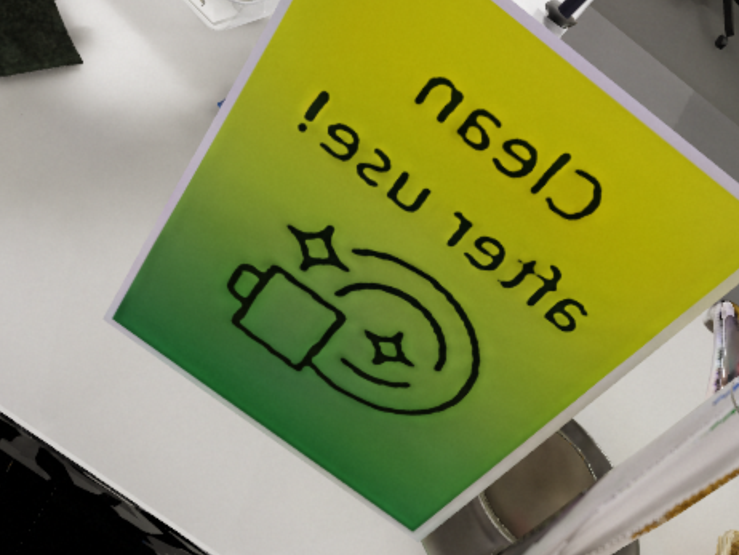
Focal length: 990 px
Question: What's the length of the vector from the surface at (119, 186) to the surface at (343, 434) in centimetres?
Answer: 35.3 centimeters

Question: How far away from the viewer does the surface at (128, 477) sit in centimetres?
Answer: 66.1 centimeters

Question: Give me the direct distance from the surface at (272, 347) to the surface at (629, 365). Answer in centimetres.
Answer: 18.3 centimeters

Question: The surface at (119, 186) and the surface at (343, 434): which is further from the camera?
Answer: the surface at (119, 186)

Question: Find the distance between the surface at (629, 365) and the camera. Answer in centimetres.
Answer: 42.4 centimeters

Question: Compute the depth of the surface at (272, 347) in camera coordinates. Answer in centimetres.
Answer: 51.1 centimeters

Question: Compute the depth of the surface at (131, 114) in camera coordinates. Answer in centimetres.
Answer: 84.2 centimeters

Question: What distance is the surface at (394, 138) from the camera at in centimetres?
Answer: 40.4 centimeters

